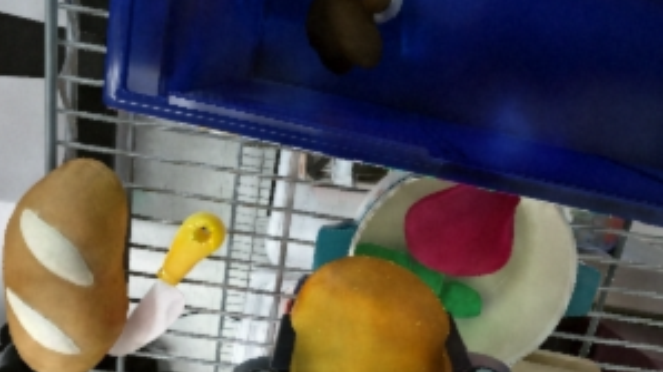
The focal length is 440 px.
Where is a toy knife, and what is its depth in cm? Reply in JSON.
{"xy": [161, 304], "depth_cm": 29.4}
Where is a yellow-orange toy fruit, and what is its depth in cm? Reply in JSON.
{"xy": [374, 312], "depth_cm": 14.5}
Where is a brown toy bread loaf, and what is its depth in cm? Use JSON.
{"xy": [52, 241], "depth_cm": 23.2}
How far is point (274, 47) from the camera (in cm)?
25.6
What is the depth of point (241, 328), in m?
0.774
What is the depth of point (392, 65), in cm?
26.0
